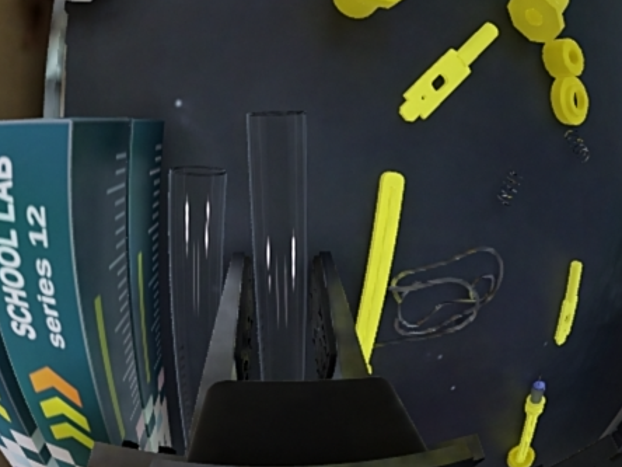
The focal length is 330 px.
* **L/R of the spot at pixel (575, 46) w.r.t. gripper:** right
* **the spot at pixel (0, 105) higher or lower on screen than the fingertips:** higher
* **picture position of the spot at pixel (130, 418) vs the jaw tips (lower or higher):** lower
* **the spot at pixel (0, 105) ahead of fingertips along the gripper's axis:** 1.4 centimetres
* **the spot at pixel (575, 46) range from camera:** 8.3 centimetres
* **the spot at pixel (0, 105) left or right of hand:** left
